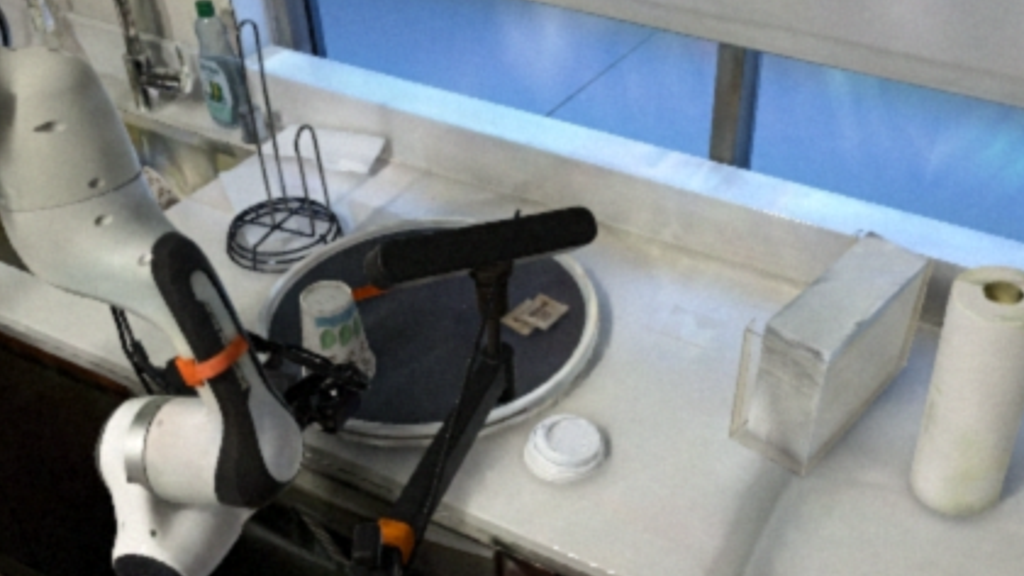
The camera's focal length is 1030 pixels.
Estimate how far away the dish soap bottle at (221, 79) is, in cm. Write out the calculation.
Real size ≈ 19.9 cm
Edge pixels: (211, 17), (230, 129)
Size in the image = √((230 − 211)² + (129 − 17)²) = 114 px
Distance from the camera = focal length × real size ÷ size in the image = 1030 × 19.9 ÷ 114 = 179.8 cm
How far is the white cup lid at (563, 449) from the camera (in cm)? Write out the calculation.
Real size ≈ 9.5 cm
Edge pixels: (524, 449), (604, 449)
Size in the image = 604 − 524 = 80 px
Distance from the camera = focal length × real size ÷ size in the image = 1030 × 9.5 ÷ 80 = 122.3 cm
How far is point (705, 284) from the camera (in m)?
1.50
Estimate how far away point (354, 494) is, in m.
1.25
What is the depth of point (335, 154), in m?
1.74
